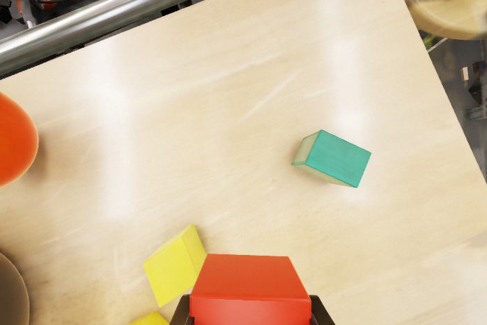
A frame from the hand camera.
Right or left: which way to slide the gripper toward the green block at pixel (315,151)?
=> right
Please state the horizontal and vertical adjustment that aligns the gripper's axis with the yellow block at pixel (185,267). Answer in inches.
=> 1.6 to the left and 0.5 down
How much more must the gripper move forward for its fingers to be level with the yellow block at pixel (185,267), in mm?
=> 62
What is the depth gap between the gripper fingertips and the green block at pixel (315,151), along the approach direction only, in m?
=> 0.059
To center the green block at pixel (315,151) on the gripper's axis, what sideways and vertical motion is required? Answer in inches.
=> 1.9 to the right and 2.6 up
